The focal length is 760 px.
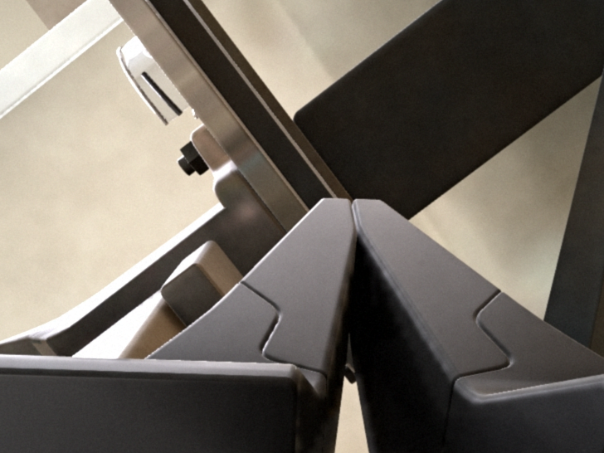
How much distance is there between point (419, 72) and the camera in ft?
1.932

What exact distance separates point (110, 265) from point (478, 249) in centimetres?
49.7

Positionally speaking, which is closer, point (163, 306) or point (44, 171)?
point (163, 306)

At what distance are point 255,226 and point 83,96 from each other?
0.769 m

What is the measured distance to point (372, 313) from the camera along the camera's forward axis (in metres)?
0.087

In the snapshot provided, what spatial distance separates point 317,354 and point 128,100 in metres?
0.995

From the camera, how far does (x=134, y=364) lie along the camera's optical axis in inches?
1.40

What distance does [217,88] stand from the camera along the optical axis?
1.096 ft

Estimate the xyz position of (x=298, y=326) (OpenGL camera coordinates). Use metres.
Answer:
(0.000, -0.009, -0.066)

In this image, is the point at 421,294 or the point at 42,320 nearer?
the point at 421,294

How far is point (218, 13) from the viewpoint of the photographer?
3.283ft

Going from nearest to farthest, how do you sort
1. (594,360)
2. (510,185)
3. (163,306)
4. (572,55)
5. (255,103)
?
(594,360), (163,306), (255,103), (572,55), (510,185)

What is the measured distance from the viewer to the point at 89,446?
0.120ft

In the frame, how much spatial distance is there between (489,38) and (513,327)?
0.555 meters

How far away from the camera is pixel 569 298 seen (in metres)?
0.438

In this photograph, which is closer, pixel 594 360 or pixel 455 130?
pixel 594 360

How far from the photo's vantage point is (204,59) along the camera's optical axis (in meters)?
0.332

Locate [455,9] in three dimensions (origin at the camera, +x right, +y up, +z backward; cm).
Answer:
(11.8, 16.7, -58.3)

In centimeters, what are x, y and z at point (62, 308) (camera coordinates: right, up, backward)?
(-32.8, -11.2, -103.4)

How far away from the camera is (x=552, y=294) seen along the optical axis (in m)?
0.446

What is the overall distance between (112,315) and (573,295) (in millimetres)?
265

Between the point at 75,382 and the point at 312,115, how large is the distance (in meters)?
0.565

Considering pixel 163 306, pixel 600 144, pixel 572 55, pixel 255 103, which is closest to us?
pixel 163 306
